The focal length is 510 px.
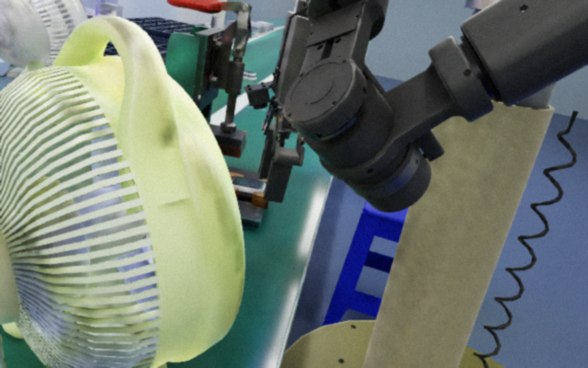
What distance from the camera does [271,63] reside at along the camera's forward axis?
2086mm

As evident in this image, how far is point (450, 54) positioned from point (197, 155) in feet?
0.665

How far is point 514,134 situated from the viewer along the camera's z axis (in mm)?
695

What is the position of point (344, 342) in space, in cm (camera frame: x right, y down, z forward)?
(11.2, 34.7, 112.5)

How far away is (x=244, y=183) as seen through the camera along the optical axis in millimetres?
731

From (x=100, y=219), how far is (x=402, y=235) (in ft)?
1.954

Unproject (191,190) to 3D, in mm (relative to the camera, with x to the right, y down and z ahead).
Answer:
(-55, 4, 277)

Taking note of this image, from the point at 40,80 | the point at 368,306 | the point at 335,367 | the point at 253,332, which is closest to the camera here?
the point at 40,80

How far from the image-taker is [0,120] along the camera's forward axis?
0.284m

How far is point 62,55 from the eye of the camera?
1.108 feet

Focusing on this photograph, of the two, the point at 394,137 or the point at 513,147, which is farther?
the point at 513,147

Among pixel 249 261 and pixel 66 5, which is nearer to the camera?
pixel 249 261

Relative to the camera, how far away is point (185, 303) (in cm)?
28.4

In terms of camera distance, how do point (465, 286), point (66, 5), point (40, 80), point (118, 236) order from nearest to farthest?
point (118, 236) < point (40, 80) < point (465, 286) < point (66, 5)

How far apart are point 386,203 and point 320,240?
6.280 feet

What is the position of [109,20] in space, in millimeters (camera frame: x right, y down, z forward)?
(-105, -93, 292)

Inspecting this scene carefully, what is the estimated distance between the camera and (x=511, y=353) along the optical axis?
180.3 centimetres

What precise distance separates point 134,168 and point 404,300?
64.9 cm

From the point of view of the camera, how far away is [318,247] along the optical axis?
2.282 meters

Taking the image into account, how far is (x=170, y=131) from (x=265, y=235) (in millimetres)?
403

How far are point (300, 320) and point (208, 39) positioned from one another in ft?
4.312

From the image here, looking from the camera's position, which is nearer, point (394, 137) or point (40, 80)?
point (40, 80)

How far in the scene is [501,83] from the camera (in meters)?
0.357
